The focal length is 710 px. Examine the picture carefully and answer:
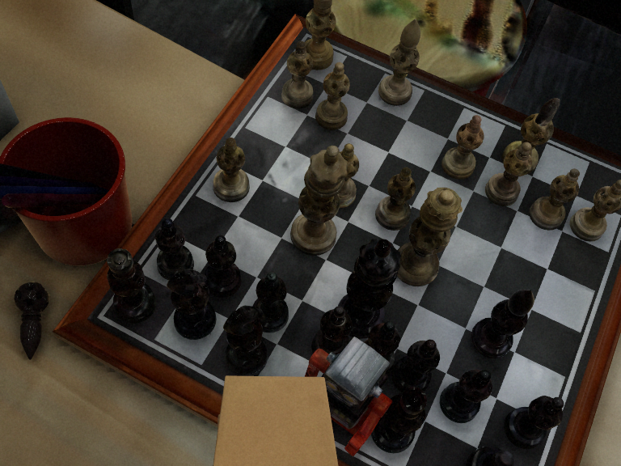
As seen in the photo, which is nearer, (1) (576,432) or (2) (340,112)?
(1) (576,432)

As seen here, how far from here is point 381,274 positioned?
17.19 inches

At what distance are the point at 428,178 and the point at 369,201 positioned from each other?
0.056 meters

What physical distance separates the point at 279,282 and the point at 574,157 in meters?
0.306

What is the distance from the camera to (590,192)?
23.79 inches

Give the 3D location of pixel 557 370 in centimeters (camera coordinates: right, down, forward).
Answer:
(18.3, 10.1, 52.4)

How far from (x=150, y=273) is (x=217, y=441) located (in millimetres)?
333

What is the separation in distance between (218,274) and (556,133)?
33.2cm

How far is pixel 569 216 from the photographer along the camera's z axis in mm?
591

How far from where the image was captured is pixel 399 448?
478 mm

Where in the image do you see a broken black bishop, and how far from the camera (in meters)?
(29,295), 0.516 meters

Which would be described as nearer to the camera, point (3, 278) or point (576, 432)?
point (576, 432)

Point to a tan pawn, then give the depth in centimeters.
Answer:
[229, 174], 55.3 centimeters

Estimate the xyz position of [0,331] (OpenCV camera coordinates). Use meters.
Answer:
(-0.231, 0.073, 0.527)

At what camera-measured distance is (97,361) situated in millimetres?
522

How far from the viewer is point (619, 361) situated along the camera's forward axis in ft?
1.815

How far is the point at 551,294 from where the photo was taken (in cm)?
55.4

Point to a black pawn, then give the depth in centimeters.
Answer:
(173,242), 49.5 centimeters

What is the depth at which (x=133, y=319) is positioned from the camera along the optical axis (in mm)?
512

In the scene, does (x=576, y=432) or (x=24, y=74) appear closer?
(x=576, y=432)
